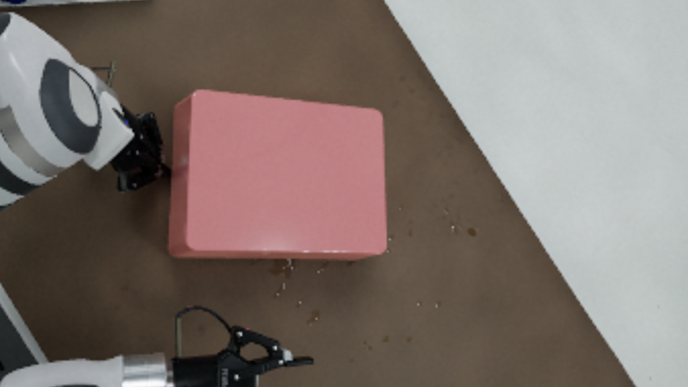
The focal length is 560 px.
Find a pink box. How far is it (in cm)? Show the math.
Position in the image: (222, 147)
Edges: (171, 173), (384, 176)
Apparent size = sqrt((384 - 171)^2 + (176 - 173)^2) = 213 px
True size: about 32.3 cm
Distance from the camera = focal length * true size / apparent size = 560 * 32.3 / 213 = 84.9 cm
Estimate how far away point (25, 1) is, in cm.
84.5
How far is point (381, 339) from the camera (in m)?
0.917
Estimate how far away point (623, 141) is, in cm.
113.6
